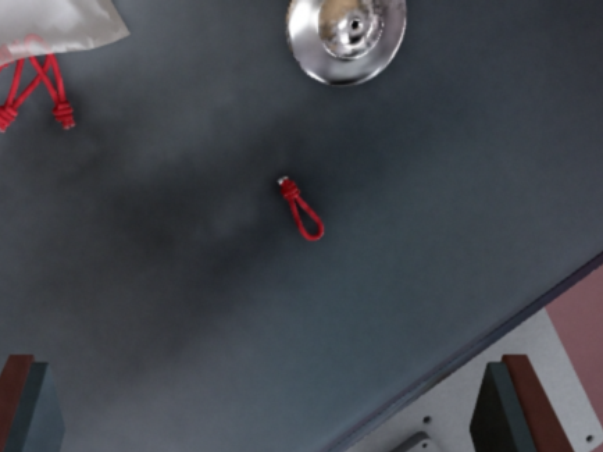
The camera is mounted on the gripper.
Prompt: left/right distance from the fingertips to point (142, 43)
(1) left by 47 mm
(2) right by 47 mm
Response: 1

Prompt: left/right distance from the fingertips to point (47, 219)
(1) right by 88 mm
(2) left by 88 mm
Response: 2

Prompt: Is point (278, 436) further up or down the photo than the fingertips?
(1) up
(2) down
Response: 2

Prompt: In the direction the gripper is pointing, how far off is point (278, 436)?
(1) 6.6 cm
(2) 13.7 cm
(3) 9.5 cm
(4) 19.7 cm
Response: 2

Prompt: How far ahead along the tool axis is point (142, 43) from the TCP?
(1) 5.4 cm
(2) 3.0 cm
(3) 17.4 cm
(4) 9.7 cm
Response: 3

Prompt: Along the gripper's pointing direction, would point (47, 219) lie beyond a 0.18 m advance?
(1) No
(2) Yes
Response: 1

